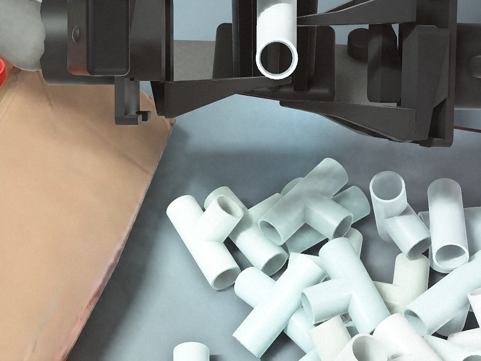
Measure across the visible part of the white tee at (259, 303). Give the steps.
Real size ≈ 7.2 cm
Edge pixels: (233, 336), (300, 253)
Apparent size = √((300 - 233)² + (336 - 253)²) = 107 px
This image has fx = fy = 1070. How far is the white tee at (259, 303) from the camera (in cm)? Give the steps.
Distance = focal length · real size / apparent size = 1070 · 7.2 / 107 = 72.0 cm
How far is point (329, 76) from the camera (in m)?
1.360
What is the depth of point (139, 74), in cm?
60.8
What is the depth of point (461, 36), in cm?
67.4
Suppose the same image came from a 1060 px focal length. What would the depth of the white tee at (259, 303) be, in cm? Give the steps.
Distance = focal length · real size / apparent size = 1060 · 7.2 / 107 = 71.3 cm
